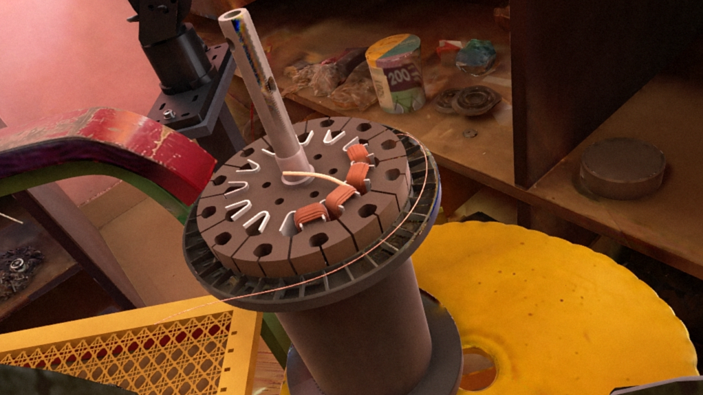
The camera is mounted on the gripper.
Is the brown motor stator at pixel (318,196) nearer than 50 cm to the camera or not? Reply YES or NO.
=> YES
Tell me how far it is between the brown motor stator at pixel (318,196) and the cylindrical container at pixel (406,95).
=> 51.1 cm
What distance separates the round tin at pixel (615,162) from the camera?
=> 52.0 cm
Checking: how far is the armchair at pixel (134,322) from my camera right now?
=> 46.5 cm
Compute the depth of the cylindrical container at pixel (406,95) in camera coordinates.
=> 73.2 cm
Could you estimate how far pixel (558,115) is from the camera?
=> 53.2 cm
